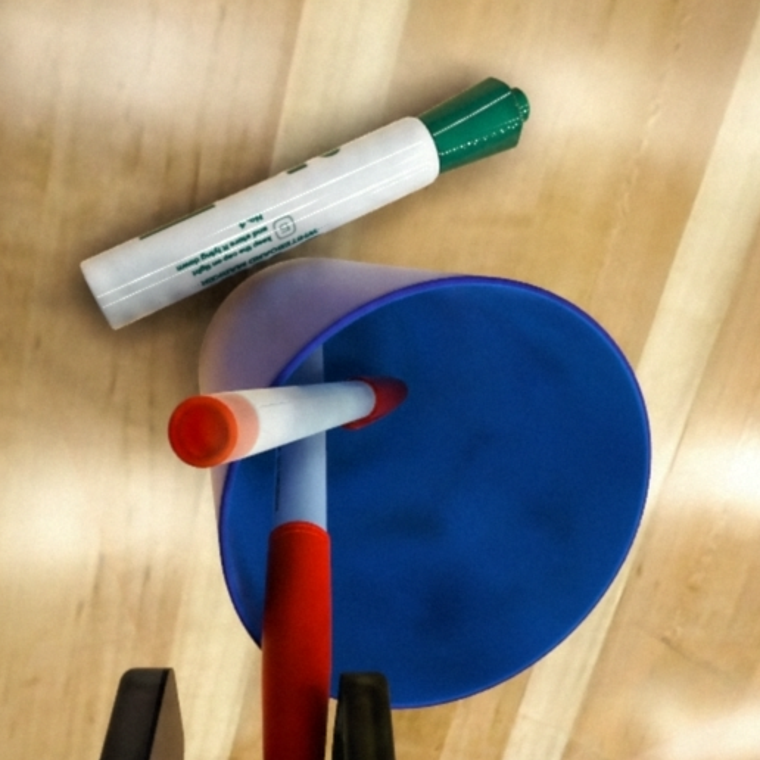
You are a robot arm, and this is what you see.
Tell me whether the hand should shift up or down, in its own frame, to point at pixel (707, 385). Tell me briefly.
The gripper should go down.

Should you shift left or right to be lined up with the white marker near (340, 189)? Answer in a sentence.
Relative to the gripper, the white marker near (340, 189) is on the right.

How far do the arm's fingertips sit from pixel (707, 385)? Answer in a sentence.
The gap between the jaw tips and pixel (707, 385) is about 8.2 in.

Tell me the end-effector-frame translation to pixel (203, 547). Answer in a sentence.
Move the gripper 1.0 in left, 2.1 in down and 3.9 in forward.

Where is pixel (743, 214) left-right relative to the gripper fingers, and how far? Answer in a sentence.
The sideways correction needed to align the end effector with pixel (743, 214) is 5.6 in right.

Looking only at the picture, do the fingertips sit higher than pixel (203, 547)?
No.

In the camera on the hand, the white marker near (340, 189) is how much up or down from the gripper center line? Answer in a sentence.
In the gripper's frame, the white marker near (340, 189) sits relative to its pointing line, up or down, at 1.9 in up.

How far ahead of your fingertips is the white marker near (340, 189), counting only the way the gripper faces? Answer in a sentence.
Along the tool axis, the white marker near (340, 189) sits beyond the tool tip by 4.5 in.

